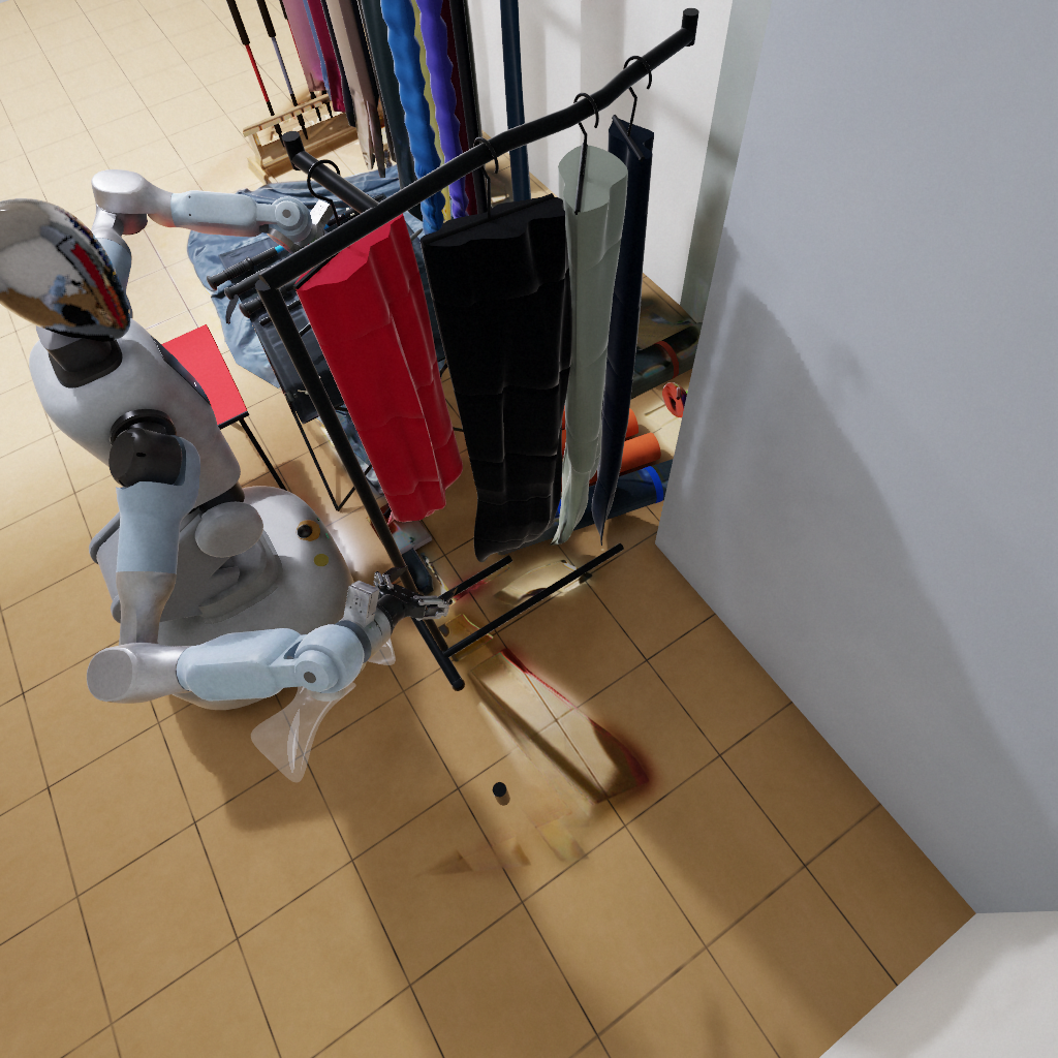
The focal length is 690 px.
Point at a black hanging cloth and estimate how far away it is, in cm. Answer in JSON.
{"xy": [509, 313], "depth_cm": 114.8}
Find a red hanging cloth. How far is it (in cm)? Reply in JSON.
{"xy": [418, 465], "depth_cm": 142.5}
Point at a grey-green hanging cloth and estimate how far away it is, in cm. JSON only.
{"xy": [596, 194], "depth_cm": 106.0}
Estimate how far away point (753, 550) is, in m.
1.590
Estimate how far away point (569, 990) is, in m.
1.538
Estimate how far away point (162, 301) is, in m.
2.722
